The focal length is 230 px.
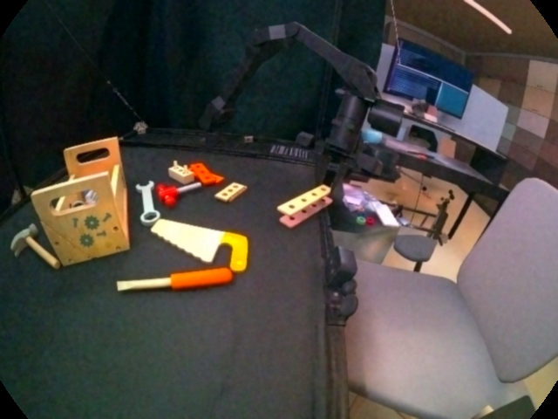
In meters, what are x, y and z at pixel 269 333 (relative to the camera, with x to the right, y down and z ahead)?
(-0.010, 0.140, 0.229)

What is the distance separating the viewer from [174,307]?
0.23m

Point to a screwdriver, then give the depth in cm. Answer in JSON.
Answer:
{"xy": [215, 278], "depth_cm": 26.4}

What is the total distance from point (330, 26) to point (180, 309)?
0.88 metres

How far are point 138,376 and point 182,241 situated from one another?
0.21 m

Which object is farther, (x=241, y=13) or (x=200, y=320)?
(x=241, y=13)

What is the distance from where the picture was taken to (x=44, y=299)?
0.568 ft

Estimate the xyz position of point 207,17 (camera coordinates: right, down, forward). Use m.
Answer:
(-0.263, -0.699, 0.583)

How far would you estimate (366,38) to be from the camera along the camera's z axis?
2.050 ft

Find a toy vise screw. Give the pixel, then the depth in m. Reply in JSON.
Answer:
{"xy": [164, 196], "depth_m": 0.401}

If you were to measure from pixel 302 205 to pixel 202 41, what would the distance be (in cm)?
74.4

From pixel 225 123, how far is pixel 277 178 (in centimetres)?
27.6

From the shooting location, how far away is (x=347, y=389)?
17.5 cm

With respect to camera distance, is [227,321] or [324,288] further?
[324,288]

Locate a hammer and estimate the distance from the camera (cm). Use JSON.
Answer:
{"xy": [25, 240], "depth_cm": 22.0}

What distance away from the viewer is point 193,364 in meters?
0.18

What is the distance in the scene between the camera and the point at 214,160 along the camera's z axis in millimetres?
619

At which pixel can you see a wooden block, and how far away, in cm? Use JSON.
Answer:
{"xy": [178, 175], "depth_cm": 48.2}

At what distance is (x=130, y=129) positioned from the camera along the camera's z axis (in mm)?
761

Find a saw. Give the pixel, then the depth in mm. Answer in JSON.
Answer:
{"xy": [179, 233], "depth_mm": 338}

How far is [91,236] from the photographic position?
24.6 cm

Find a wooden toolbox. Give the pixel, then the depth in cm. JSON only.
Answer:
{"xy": [63, 229], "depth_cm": 21.2}

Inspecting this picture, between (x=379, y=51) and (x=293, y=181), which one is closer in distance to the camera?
(x=293, y=181)
